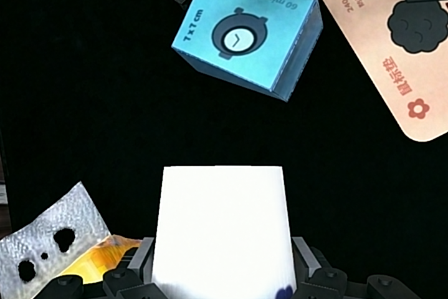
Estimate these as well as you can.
From the wrist camera view, is the small blue box at <239, 20> on the gripper's left side? Answer in JSON. Answer: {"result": false}
Determine if the end effector, advanced 5.9 centimeters along its pointing direction, would still be short of the small blue box at <239, 20>. Answer in JSON. Answer: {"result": true}
